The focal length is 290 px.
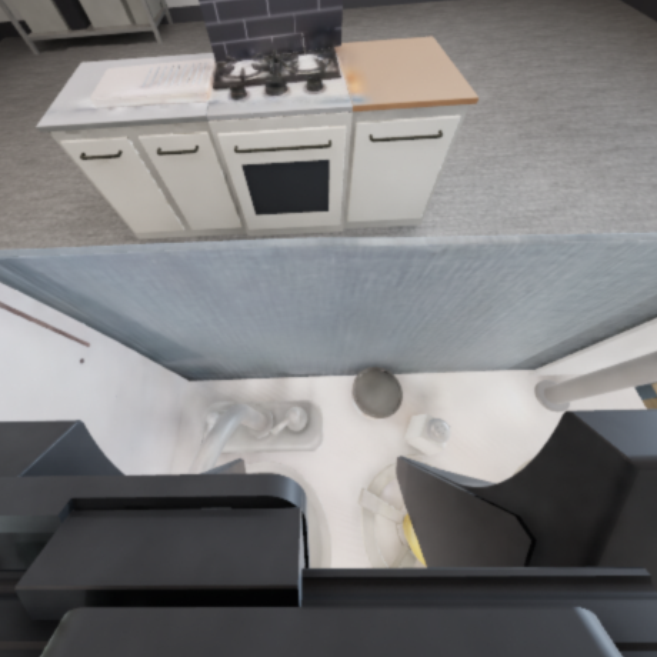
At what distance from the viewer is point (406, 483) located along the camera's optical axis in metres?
0.14

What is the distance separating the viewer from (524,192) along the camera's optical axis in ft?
4.09

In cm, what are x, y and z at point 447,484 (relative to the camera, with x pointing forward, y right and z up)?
(10.2, 3.5, -4.5)

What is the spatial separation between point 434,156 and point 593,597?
105.1 centimetres

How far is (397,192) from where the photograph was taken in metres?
0.98

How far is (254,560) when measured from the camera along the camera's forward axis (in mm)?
35

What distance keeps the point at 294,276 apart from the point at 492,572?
172 mm

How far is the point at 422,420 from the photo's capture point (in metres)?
0.37

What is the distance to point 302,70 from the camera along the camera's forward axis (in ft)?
2.42

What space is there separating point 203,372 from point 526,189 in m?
1.50

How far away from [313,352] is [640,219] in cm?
158.2

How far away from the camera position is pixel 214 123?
694 millimetres

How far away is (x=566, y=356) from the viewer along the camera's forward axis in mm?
386

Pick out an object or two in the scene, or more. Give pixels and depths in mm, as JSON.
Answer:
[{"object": "salt shaker", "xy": [420, 422], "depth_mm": 373}, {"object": "can", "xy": [369, 394], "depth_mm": 395}, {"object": "tap", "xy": [210, 452], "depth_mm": 251}]

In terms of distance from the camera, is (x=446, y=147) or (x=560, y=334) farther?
(x=446, y=147)

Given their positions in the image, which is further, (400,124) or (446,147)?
(446,147)

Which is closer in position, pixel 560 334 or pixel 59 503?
pixel 59 503

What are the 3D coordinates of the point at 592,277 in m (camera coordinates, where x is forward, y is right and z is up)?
(0.211, 0.179, 0.041)
